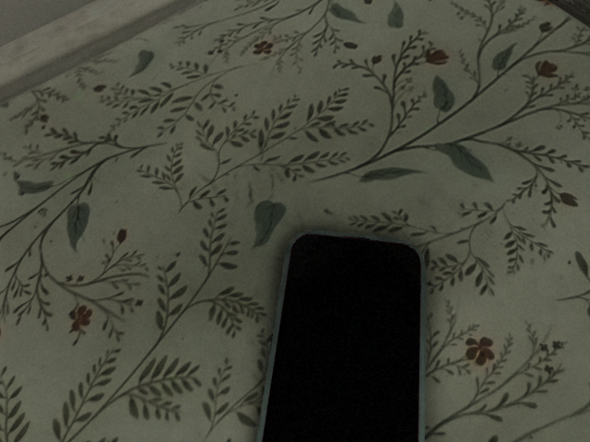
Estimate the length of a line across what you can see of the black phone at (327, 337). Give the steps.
Physical size ≈ 7.0 cm
Edges: (277, 337), (420, 339)
Size in the image = √((420 − 277)² + (339 − 337)²) = 143 px
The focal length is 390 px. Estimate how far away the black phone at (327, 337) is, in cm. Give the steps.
Distance = focal length × physical size / size in the image = 390 × 7.0 / 143 = 19.1 cm
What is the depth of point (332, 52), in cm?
29.1
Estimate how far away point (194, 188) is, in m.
0.249
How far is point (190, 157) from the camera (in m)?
0.259
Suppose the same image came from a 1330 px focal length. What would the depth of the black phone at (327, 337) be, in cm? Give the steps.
Distance = focal length × physical size / size in the image = 1330 × 7.0 / 143 = 65.1 cm
